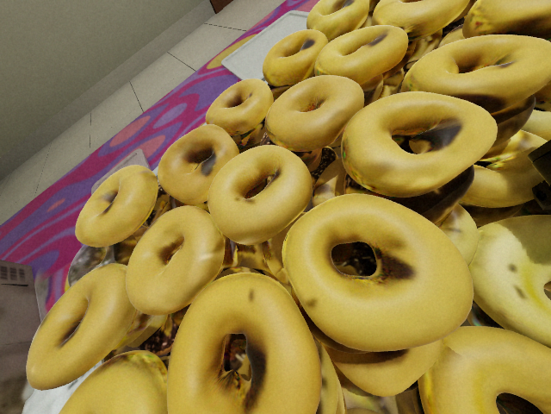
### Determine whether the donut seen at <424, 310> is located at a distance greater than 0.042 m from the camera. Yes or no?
Yes.

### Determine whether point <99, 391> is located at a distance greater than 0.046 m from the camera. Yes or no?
Yes.

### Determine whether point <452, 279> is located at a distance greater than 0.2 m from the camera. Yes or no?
No.

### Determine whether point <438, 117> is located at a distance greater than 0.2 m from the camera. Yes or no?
No.

